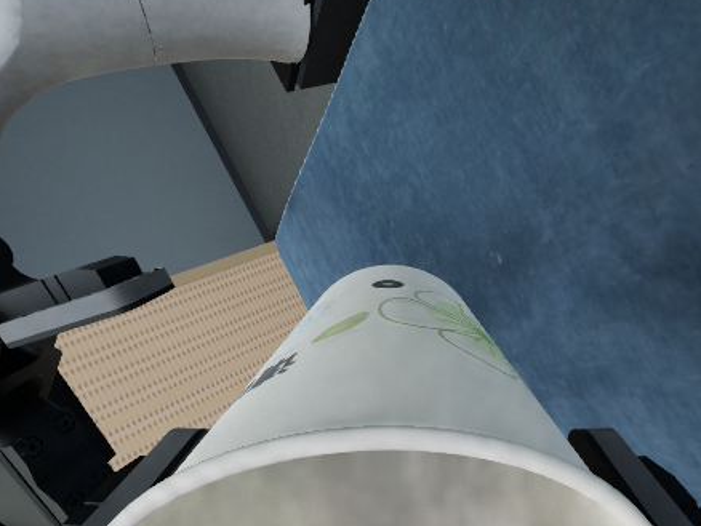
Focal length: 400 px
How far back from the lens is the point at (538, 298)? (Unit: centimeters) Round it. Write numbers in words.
twenty-nine centimetres
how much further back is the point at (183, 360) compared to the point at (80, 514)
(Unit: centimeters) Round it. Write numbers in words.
ninety-nine centimetres
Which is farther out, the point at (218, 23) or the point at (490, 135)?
the point at (218, 23)
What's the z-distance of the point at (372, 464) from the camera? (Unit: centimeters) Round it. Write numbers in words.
eleven centimetres
